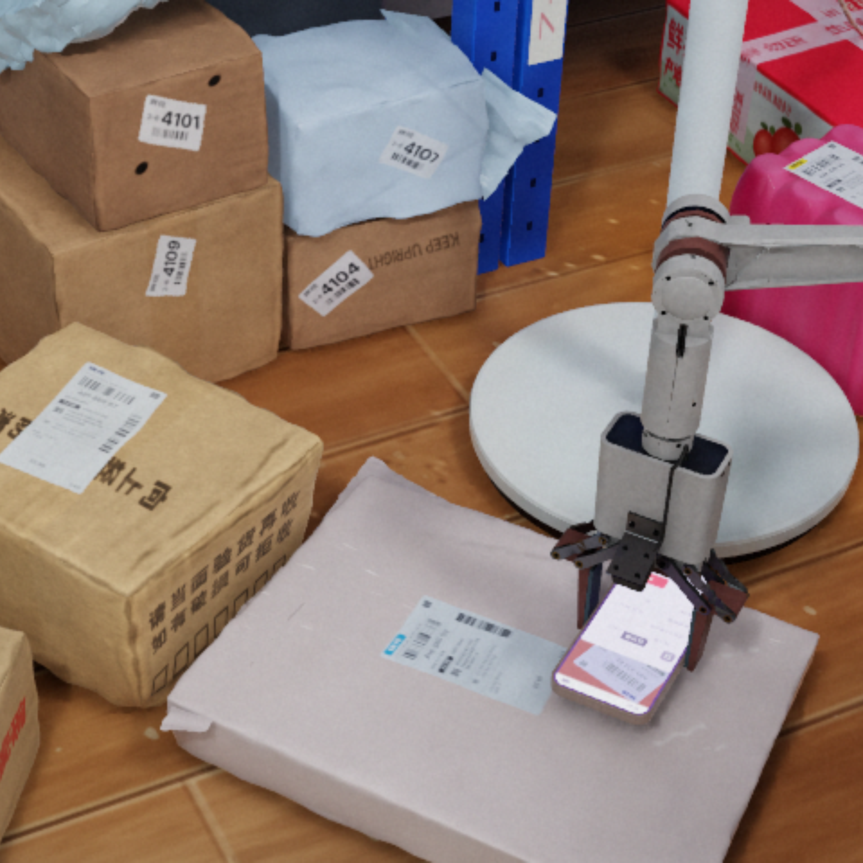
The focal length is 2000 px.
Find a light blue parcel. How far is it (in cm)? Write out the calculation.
Position in the image: (461, 133)
Edge pixels: (385, 11), (426, 213)
Size in pixels = sqrt((426 - 385)^2 + (213 - 11)^2) = 206 px
True size ≈ 19.9 cm
Distance from the camera = focal length * true size / size in pixels = 2000 * 19.9 / 206 = 193.2 cm
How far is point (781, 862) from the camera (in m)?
1.433
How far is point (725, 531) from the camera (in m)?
1.653
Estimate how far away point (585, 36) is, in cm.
239.2
